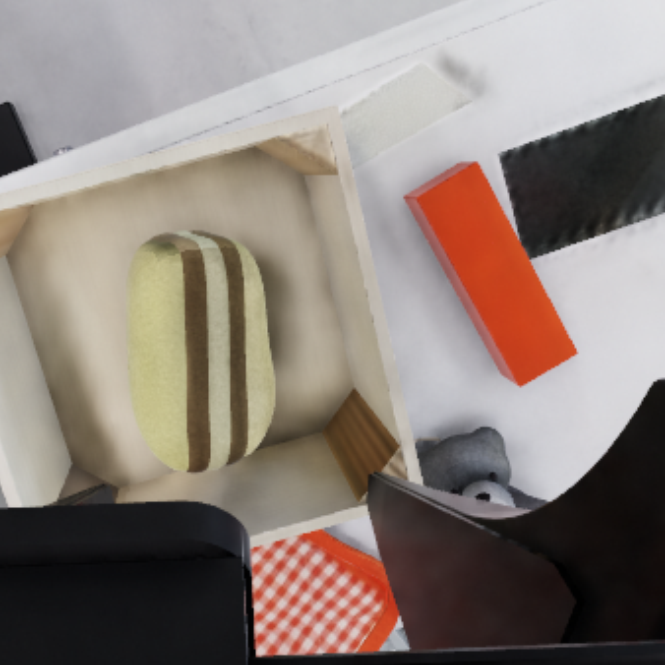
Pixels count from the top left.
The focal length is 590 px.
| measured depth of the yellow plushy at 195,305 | 18.6 cm. |
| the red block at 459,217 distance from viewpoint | 23.9 cm. |
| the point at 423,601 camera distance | 12.8 cm. |
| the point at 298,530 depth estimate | 20.7 cm. |
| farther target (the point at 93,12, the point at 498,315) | The point at 93,12. |
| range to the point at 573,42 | 24.7 cm. |
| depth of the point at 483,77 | 24.3 cm. |
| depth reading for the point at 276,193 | 23.1 cm. |
